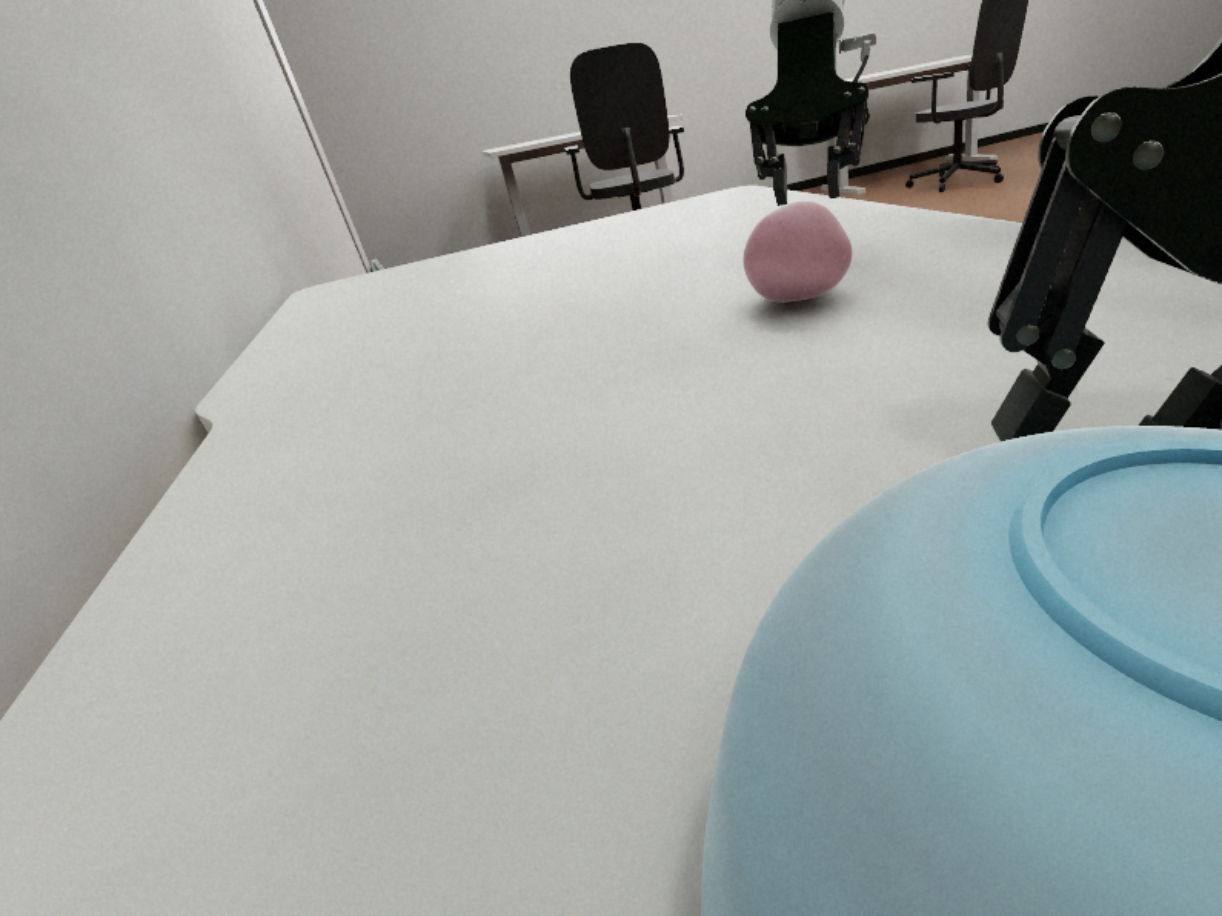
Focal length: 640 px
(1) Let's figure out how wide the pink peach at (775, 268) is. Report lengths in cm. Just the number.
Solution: 6.4
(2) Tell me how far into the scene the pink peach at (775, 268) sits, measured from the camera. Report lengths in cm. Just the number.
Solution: 37.8
